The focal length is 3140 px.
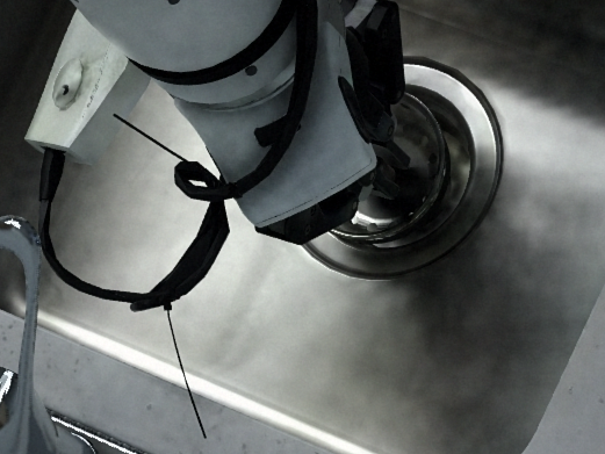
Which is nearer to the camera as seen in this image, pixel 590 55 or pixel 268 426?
pixel 268 426

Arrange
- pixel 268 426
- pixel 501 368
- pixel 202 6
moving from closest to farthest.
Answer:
pixel 202 6, pixel 268 426, pixel 501 368

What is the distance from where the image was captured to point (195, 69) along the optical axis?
4.438ft

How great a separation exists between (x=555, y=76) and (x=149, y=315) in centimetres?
24.4

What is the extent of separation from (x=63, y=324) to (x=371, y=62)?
0.223m

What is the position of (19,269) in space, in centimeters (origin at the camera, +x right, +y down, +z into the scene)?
(-15.0, 2.3, 166.1)

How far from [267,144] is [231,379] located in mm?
238

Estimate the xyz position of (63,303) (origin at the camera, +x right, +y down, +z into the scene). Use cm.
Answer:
(-12.5, 4.0, 164.6)

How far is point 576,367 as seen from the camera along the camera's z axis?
1.376 meters

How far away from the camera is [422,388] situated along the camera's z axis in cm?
156.3

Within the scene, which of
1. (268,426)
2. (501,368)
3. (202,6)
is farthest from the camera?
(501,368)

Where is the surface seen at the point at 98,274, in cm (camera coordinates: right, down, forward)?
(-10.7, 2.5, 164.5)

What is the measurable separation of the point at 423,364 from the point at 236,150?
0.219m

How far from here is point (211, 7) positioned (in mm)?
1312

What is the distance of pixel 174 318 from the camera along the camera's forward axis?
1.622 meters

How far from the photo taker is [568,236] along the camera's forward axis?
156.3cm

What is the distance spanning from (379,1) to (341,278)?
0.503 ft

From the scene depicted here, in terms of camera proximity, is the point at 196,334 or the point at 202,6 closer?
the point at 202,6

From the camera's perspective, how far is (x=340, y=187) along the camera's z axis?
1396mm

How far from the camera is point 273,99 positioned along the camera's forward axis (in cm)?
139.3

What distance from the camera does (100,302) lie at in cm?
164.0

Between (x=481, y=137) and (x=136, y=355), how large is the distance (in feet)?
0.691
